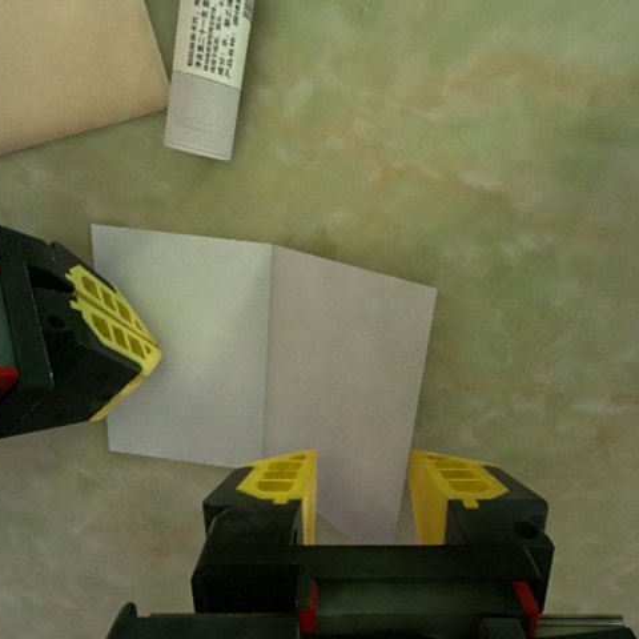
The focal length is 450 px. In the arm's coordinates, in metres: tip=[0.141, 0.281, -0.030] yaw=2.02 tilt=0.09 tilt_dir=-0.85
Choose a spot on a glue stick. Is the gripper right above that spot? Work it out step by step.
Glue stick: pixel (204, 45)
Where the gripper would land: (363, 449)
Gap right in the image ≈ -0.060 m
Gap up in the image ≈ 0.152 m
Image right, in the arm's axes = (cos(yaw), sin(yaw)) = (cos(2.02), sin(2.02)) = (-0.434, 0.901)
Image up, in the arm's axes = (-sin(yaw), cos(yaw)) = (-0.901, -0.434)
Move = gap right × image right + gap up × image up = -0.060 × (-0.434, 0.901) + 0.152 × (-0.901, -0.434) = (-0.111, -0.120) m
Goal = tip + move = (0.141, 0.281) + (-0.111, -0.120) = (0.030, 0.161) m
Distance to move = √((-0.111)² + (-0.120)²) = 0.163 m
Lined up (within 0.02 m)? 0.163 ≥ 0.02, so no
